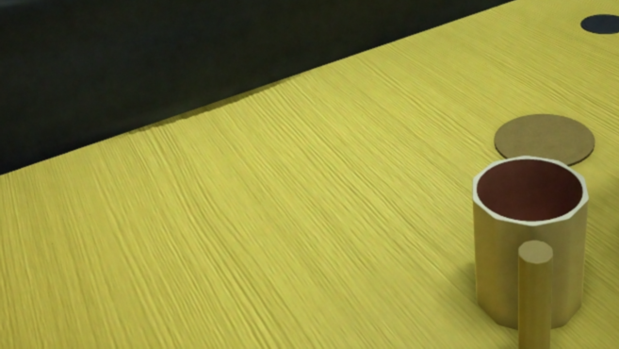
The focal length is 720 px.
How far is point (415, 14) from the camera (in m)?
0.994
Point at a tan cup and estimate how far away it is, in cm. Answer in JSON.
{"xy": [535, 272], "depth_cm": 45.1}
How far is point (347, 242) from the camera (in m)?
0.641
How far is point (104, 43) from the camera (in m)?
0.754
